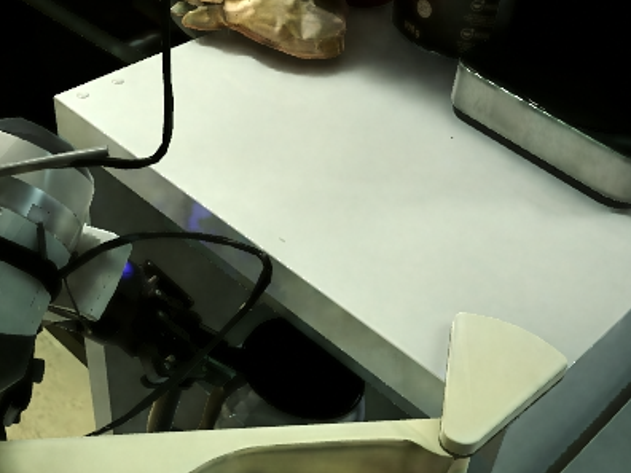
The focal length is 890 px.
Which of point (137,75) and point (388,18) is at the greater distance from the camera? Point (388,18)
Is point (105,53) nearer the camera than point (394,424), or is it the reverse? Point (394,424)
Pick the nearer of point (29,99) and point (61,96). Point (61,96)
How far is point (464,39) from where the picture was taken (cm)? Around 86.1 cm
How far is point (394,424) located from point (105,53) (cm)? Around 131.6 cm
